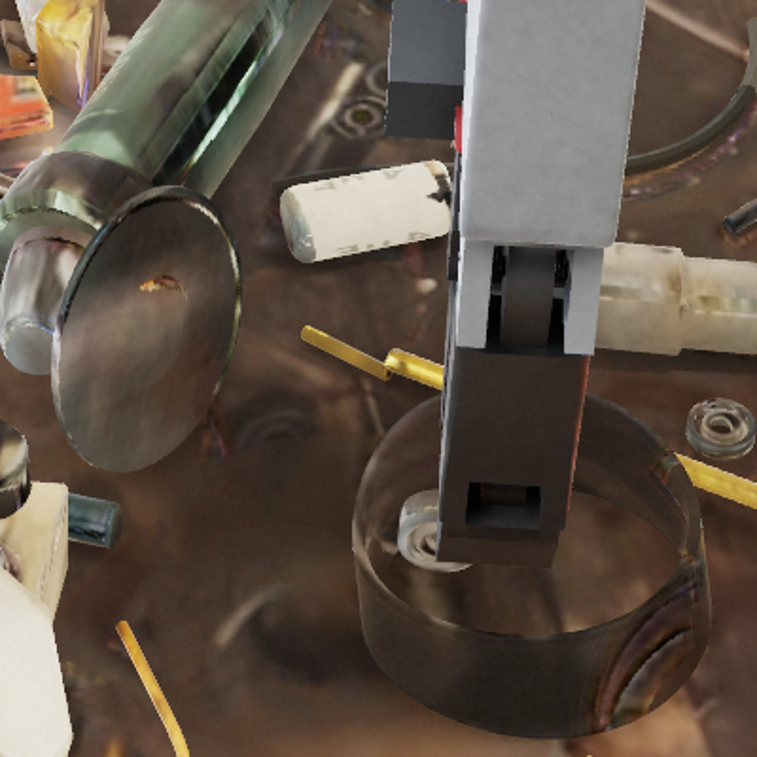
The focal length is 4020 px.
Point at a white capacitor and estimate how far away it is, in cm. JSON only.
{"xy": [330, 229], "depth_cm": 147.6}
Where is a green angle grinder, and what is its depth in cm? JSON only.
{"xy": [129, 347], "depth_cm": 138.9}
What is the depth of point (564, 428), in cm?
123.7
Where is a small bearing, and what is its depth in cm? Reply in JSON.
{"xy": [723, 411], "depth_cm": 142.5}
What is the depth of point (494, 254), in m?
1.204
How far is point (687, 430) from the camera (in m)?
1.423
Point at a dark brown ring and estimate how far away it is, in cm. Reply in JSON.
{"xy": [608, 684], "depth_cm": 132.9}
